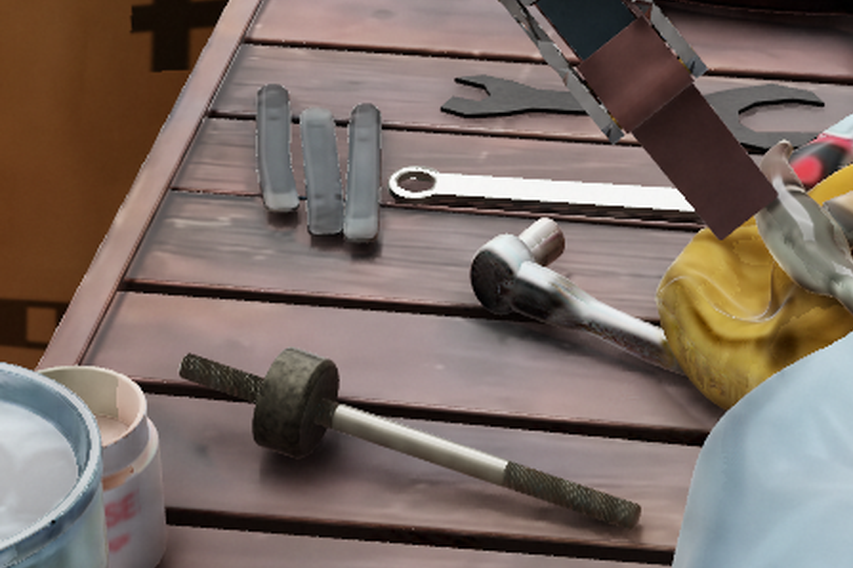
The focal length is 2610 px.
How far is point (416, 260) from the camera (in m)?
1.031
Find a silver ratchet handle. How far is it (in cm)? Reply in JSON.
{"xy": [516, 273], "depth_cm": 98.1}
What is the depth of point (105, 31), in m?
1.973
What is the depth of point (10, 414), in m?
0.654
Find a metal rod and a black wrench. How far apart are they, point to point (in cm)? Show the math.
Metal rod: pixel (281, 424), depth ≈ 89.5 cm
Black wrench: pixel (502, 101), depth ≈ 113.9 cm
Difference in the image plane ≈ 14.4 cm
Depth difference = 113.9 − 89.5 = 24.4 cm
Total distance = √(difference in the image plane² + depth difference²) = √(14.4² + 24.4²) = 28.3 cm
